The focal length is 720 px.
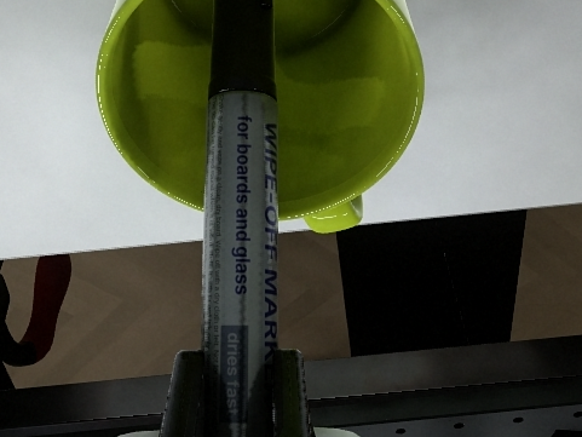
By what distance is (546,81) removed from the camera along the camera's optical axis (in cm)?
29.5

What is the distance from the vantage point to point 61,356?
5.244ft

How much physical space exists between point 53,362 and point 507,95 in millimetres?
1502

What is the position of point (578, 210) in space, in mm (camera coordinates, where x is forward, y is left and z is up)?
(1341, -526, 16)

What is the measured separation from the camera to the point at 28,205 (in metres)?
0.334

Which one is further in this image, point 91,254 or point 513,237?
point 91,254

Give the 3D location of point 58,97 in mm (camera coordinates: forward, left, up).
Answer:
(293, 96, 50)

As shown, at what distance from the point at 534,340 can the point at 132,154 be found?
27.4 centimetres

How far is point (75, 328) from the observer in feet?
5.032

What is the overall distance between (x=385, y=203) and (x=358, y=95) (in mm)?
117

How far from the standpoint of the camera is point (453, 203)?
0.341 meters

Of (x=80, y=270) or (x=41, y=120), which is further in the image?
(x=80, y=270)

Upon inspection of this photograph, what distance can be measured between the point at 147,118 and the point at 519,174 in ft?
0.617

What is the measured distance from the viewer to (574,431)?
386 mm

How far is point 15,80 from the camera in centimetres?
28.7

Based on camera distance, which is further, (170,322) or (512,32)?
(170,322)

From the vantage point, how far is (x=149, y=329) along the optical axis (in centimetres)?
154.3

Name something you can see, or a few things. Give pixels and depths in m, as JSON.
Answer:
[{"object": "marker", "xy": [231, 383], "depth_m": 0.162}]
